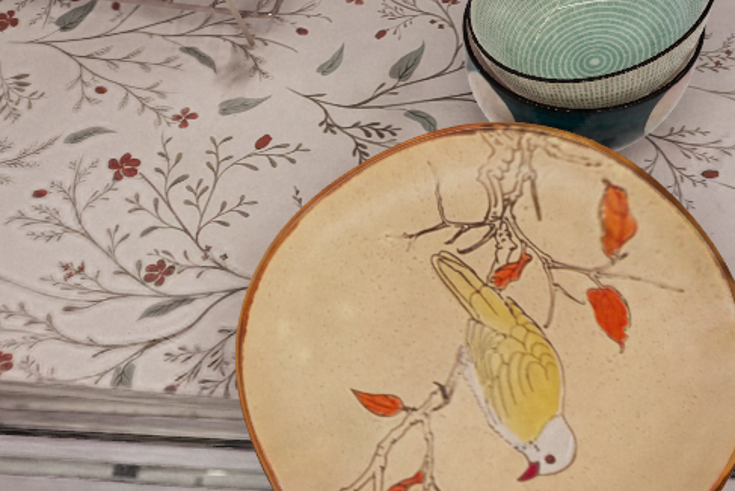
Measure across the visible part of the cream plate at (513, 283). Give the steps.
Physical size: about 19.6 cm
Edge pixels: (268, 483), (721, 256)
Size in pixels = sqrt((721 - 268)^2 + (483 - 256)^2) = 507 px
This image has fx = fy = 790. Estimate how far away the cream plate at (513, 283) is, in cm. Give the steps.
Depth = focal length * physical size / size in pixels = 790 * 19.6 / 507 = 30.5 cm
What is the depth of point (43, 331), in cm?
41.7
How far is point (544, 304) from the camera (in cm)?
32.9
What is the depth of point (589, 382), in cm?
31.4
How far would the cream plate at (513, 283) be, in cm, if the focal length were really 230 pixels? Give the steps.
Depth = focal length * physical size / size in pixels = 230 * 19.6 / 507 = 8.9 cm
